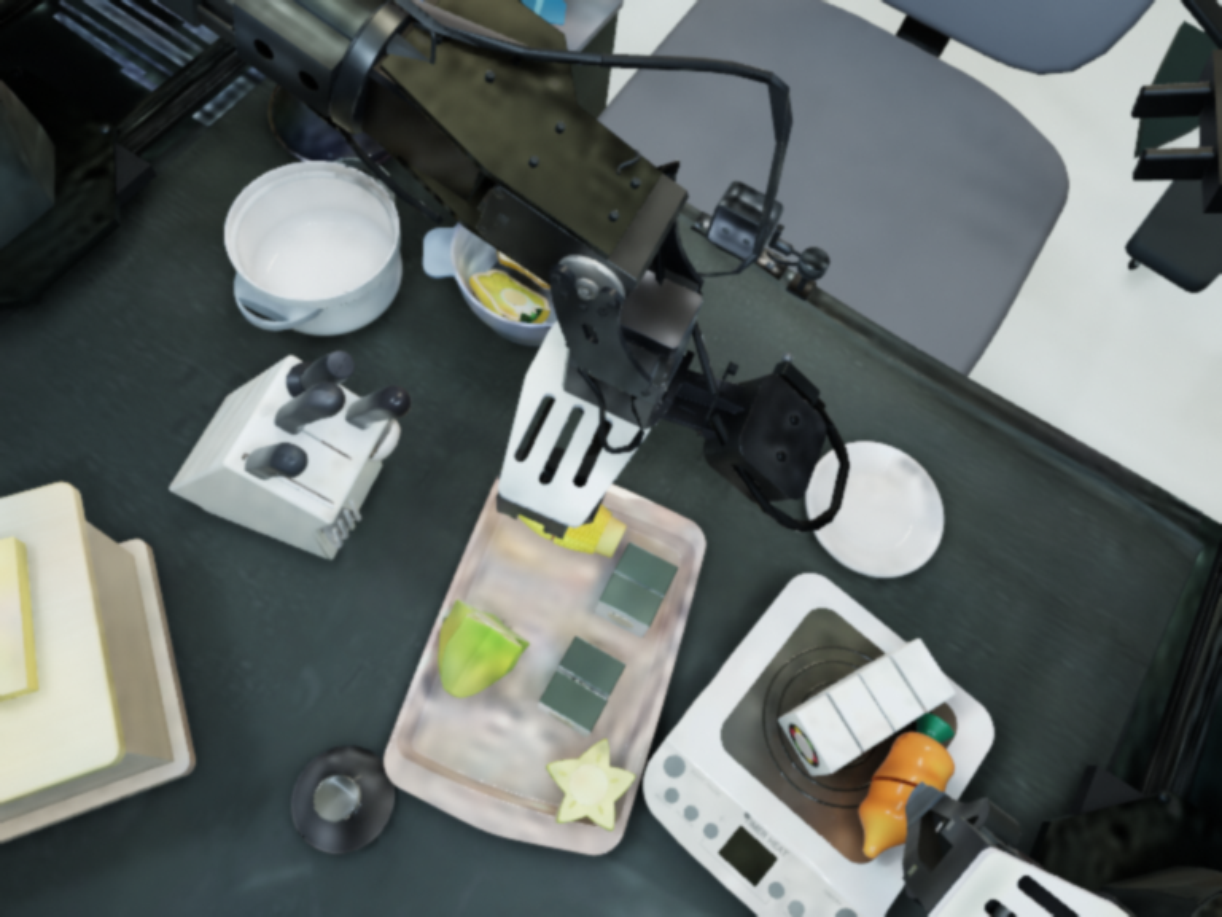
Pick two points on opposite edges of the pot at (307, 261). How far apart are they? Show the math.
True span ≈ 12.3 cm
Edge pixels: (306, 162), (321, 335)
Span in pixels = sqrt((321 - 306)^2 + (335 - 162)^2) = 174 px
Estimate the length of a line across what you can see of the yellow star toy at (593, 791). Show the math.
True span ≈ 4.1 cm
Edge pixels: (587, 750), (599, 825)
Span in pixels = sqrt((599 - 587)^2 + (825 - 750)^2) = 76 px
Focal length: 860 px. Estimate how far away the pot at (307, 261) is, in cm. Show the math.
Distance = focal length * true span / span in pixels = 860 * 12.3 / 174 = 60.8 cm
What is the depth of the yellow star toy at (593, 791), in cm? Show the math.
Distance = focal length * true span / span in pixels = 860 * 4.1 / 76 = 46.4 cm
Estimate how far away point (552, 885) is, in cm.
50.1
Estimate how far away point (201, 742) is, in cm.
51.0
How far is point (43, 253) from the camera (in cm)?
58.8
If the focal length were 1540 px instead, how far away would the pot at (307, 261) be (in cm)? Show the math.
Distance = focal length * true span / span in pixels = 1540 * 12.3 / 174 = 108.9 cm
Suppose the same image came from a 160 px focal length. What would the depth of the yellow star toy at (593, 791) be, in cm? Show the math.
Distance = focal length * true span / span in pixels = 160 * 4.1 / 76 = 8.6 cm
